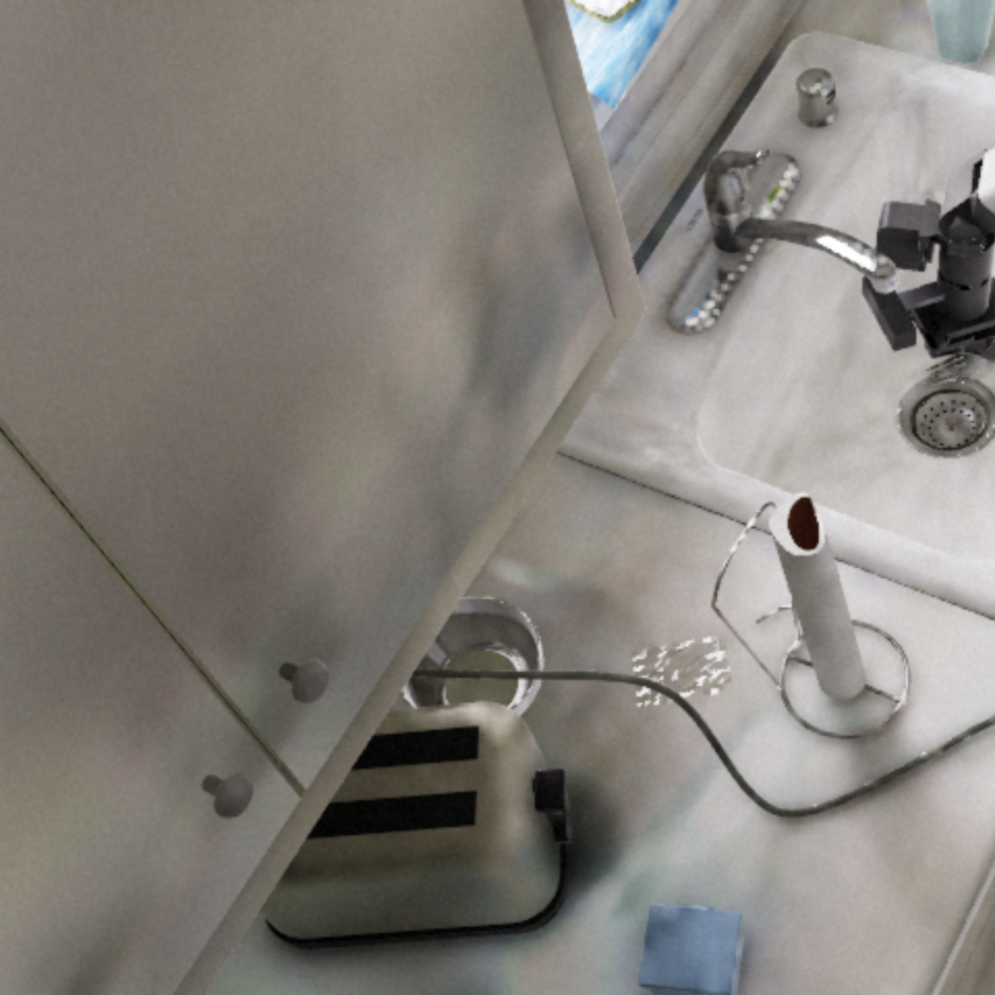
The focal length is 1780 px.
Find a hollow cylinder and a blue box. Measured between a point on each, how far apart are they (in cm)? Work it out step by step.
Hollow cylinder: pixel (786, 521), depth: about 139.8 cm
Blue box: pixel (691, 940), depth: about 147.3 cm
Offset in the image plane: about 35.5 cm
Depth offset = 147.3 - 139.8 = 7.5 cm
Total distance = sqrt(offset in the image plane^2 + depth offset^2) = sqrt(35.5^2 + 7.5^2) = 36.3 cm
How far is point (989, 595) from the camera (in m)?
1.640
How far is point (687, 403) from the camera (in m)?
1.825
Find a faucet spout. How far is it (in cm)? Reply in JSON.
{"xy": [786, 231], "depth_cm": 178.3}
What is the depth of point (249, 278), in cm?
88.2
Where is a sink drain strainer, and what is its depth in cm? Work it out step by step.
Pixel: (950, 423)
Opposite edges: (927, 443), (973, 398)
Size in the image = sqrt((973 - 927)^2 + (443 - 398)^2) = 64 px
Actual size: about 7.4 cm
Depth = focal length * actual size / size in the image = 1780 * 7.4 / 64 = 205.8 cm
